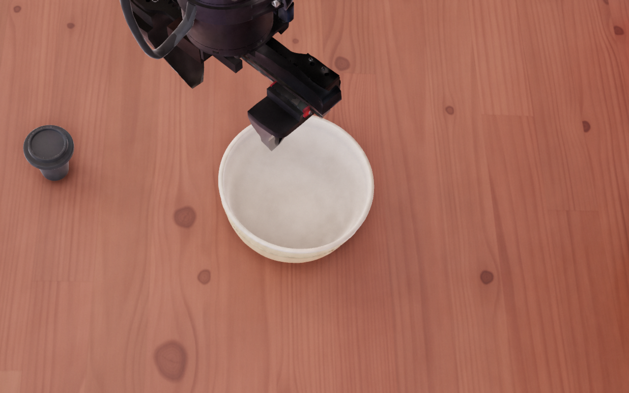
(1) How far off is pixel (502, 50) from whoever took this picture, in millimeters? Digits only.
Solution: 836
(2) How far off is pixel (248, 281) from whoever took this picture, in millimeters? Digits only.
Solution: 713
(3) How far off is the dark grey container at (57, 145) from whoever took this picture, in millimeters? Digits only.
Solution: 697
(4) How far off is the cream bowl at (317, 160) from whoever took this picture, in millimeters? Digits only.
Solution: 742
